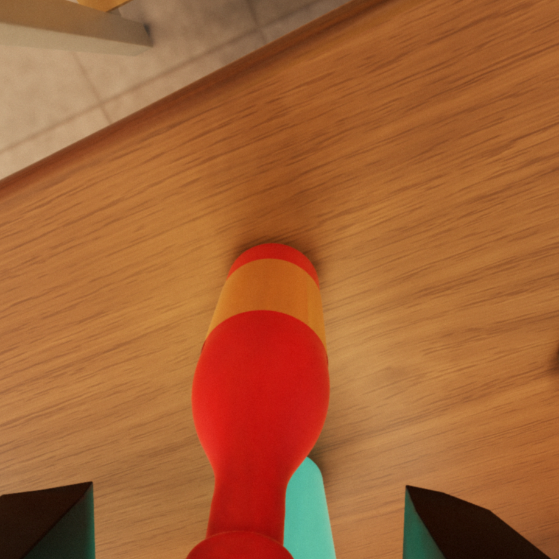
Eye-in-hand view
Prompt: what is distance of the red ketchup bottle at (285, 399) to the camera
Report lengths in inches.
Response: ~3.5 inches.

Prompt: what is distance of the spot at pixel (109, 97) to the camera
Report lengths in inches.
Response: ~31.5 inches.

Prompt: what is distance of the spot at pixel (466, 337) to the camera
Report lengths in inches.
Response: ~6.6 inches.

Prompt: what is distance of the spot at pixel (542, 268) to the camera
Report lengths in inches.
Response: ~6.2 inches.

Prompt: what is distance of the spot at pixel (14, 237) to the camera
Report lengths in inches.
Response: ~6.2 inches.

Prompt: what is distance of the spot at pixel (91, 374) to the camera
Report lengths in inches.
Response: ~7.1 inches.

